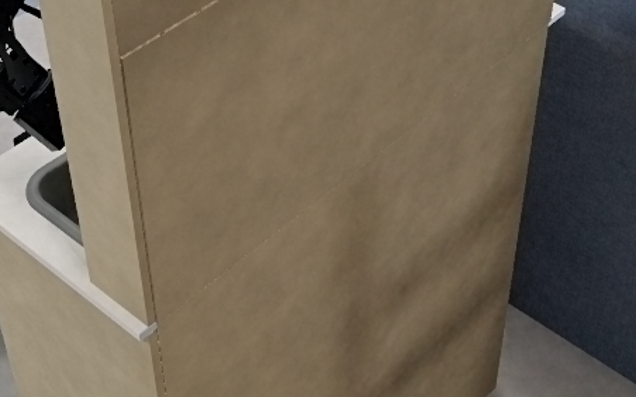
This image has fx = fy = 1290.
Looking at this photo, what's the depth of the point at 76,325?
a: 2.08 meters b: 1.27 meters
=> b
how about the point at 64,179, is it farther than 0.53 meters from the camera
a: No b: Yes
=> b
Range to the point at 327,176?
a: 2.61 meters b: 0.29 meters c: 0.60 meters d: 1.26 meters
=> d
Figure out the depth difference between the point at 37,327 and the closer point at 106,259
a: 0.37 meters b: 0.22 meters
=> b
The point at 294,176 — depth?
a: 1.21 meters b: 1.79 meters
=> a
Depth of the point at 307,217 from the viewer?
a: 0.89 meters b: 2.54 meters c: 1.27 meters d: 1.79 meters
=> c
